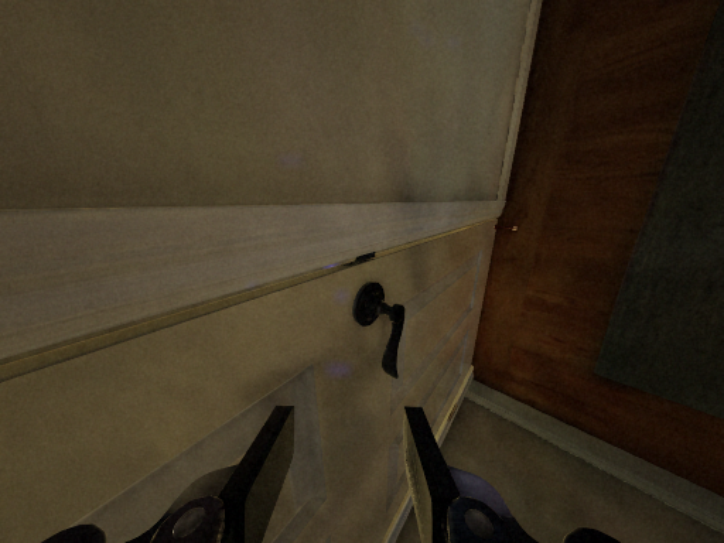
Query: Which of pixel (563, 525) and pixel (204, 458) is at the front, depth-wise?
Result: pixel (204, 458)
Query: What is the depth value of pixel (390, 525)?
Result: ~604 mm
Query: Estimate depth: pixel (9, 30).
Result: ~84 mm
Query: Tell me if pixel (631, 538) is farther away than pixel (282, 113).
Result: yep
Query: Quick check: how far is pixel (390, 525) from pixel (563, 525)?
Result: ~556 mm
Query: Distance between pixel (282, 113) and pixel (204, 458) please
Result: ~295 mm
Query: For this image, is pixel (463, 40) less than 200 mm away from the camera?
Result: nope
